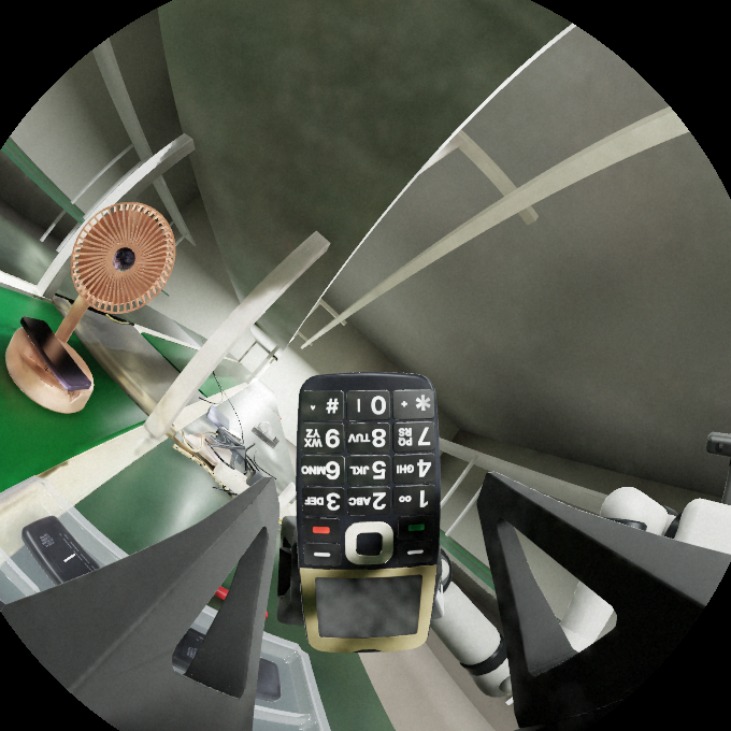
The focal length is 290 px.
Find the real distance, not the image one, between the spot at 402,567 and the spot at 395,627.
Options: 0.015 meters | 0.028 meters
0.028 meters
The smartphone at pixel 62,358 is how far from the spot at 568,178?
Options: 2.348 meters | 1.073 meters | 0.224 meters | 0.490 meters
1.073 meters
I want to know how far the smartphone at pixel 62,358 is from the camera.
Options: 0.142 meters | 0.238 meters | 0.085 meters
0.238 meters
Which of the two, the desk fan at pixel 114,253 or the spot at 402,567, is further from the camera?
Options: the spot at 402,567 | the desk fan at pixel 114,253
the desk fan at pixel 114,253
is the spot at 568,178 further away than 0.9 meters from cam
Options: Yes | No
No
